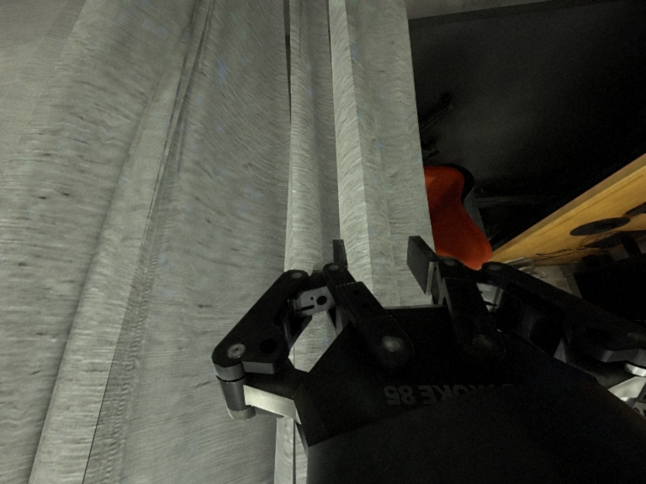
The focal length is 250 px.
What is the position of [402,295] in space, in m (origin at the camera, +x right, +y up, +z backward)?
(0.091, -0.061, -0.289)

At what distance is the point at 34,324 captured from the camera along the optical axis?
17.9cm

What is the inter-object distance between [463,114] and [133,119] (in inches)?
75.30

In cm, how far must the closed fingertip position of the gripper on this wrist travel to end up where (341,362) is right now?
10.5

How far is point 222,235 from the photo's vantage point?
1.008 ft

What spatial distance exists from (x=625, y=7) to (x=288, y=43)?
5.038 ft

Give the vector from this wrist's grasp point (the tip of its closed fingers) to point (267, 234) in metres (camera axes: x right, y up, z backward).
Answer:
(-0.116, 0.017, -0.194)

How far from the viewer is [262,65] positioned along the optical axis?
0.503 meters

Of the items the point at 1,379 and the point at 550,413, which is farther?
the point at 1,379

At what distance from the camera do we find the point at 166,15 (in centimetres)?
32.5

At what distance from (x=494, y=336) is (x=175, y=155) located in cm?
31.2

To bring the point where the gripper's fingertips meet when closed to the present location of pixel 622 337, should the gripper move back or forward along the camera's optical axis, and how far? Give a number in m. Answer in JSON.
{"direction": "back", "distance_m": 0.097}

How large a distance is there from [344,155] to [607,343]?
0.243m

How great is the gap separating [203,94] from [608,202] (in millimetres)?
1788

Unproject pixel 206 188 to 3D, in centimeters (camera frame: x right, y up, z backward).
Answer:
(-13.8, 6.3, -29.7)

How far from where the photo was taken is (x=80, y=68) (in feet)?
0.800

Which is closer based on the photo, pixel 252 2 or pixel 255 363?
pixel 255 363

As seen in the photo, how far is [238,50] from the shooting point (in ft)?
1.436

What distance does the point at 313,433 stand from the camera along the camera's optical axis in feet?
0.199

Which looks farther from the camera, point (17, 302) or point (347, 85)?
point (347, 85)

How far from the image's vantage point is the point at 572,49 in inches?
50.93

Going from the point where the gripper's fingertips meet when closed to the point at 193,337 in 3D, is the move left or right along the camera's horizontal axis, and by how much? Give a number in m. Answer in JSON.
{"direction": "left", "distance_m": 0.159}

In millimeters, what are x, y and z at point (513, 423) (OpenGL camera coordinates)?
(25, -24, -33)

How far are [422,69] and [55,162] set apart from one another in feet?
5.354

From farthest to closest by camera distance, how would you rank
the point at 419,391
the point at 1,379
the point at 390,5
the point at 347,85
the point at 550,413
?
the point at 390,5 → the point at 347,85 → the point at 1,379 → the point at 419,391 → the point at 550,413

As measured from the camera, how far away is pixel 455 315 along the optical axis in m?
0.082

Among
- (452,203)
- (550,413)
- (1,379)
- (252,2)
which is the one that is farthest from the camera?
(452,203)
